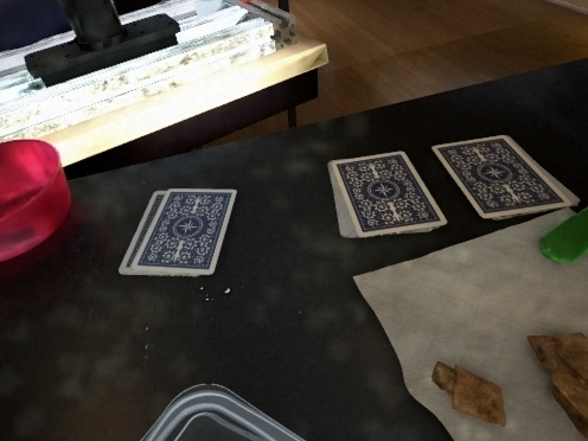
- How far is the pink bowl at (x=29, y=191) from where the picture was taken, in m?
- 0.33 m
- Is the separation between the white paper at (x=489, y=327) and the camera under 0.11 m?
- no
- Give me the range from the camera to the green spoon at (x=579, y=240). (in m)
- 0.26 m
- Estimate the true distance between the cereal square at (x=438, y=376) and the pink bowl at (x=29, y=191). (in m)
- 0.37 m
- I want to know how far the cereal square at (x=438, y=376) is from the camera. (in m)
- 0.21 m
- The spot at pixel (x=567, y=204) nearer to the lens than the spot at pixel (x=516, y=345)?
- no
